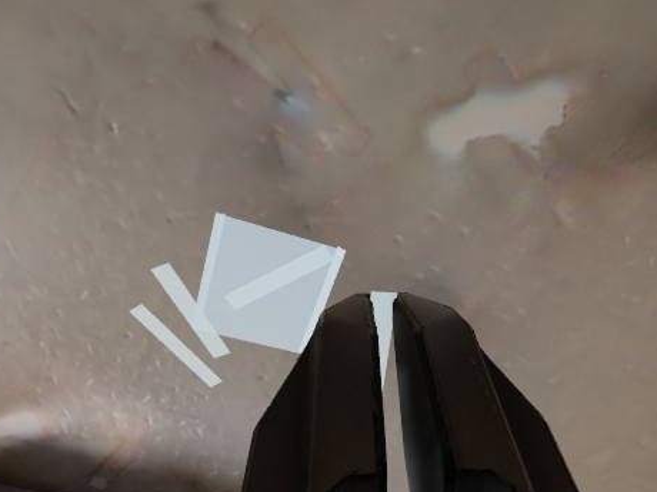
> Is the white strip at <159, 330> on the left or right of the gripper as seen in the photo?
left
> So if I just push forward from here, do I pass within 21 mm of the insulator sheet at <272, 308>? Return a boolean.
false
> tcp to the insulator sheet at <272, 308> along the approach axis, how far
[millimeters] Leave out the unit.
27
> Still short of the white strip at <159, 330> after the jaws advance 60 mm straight ahead? Return a boolean.
false
